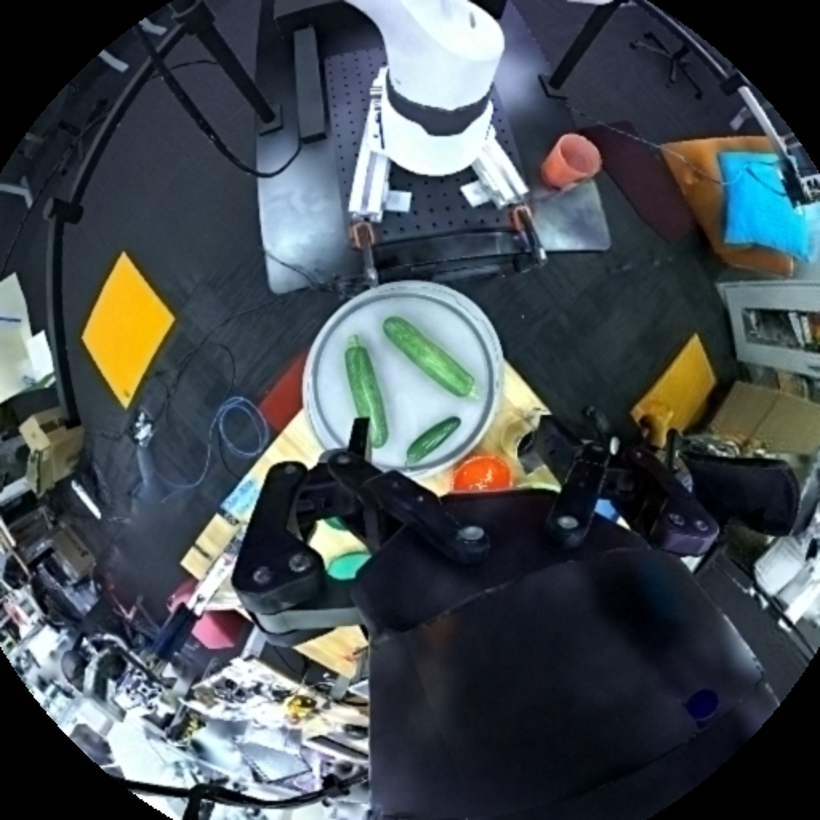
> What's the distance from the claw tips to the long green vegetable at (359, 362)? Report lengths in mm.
348 mm.
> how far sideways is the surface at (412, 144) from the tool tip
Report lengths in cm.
Left 1.1 cm.
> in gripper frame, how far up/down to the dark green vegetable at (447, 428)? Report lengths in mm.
Down 165 mm.
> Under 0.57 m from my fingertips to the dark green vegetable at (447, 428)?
Yes.
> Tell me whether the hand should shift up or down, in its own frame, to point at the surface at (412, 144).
Up.
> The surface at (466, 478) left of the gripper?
No.
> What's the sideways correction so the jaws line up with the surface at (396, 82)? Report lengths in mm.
Left 31 mm.
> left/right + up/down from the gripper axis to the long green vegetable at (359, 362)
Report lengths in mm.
Left 89 mm / down 53 mm.
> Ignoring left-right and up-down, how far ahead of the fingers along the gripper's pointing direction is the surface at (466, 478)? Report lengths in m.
0.329 m.
